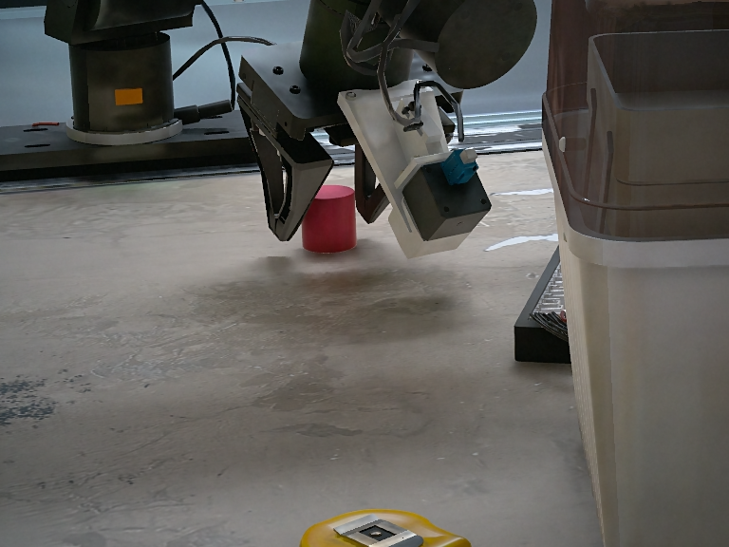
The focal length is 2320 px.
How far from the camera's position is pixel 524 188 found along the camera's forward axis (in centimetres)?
135.6

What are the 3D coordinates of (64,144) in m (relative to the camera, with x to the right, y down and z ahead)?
(-0.184, -0.079, 1.421)

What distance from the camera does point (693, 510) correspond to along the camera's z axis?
0.816m

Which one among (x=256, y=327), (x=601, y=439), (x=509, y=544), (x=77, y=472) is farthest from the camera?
(x=256, y=327)

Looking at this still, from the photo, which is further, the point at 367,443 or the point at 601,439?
the point at 367,443

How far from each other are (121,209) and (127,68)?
0.104 m

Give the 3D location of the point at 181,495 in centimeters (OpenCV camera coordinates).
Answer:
(-7.3, 8.9, 92.9)

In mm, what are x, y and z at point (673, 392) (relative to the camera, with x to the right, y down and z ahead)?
(106, 41, 798)

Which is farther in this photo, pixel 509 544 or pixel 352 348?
pixel 352 348

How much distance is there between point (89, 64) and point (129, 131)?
1.86 inches

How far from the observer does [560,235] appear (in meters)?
0.921

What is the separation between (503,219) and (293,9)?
0.643 metres

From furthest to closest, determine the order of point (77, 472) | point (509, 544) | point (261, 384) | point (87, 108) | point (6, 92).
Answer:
1. point (6, 92)
2. point (87, 108)
3. point (261, 384)
4. point (77, 472)
5. point (509, 544)

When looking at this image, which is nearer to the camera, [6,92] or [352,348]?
[352,348]

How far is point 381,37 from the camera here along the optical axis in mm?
1154

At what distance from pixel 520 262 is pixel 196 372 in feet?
0.728

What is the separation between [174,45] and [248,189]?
16.81 inches

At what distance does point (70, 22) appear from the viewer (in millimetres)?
1385

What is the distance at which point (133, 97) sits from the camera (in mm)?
1406

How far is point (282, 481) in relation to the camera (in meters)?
0.938

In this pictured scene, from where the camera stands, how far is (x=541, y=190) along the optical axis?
1.351 metres

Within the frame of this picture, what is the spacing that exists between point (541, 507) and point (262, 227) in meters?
0.431

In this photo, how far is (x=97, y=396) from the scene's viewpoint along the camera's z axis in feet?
3.423
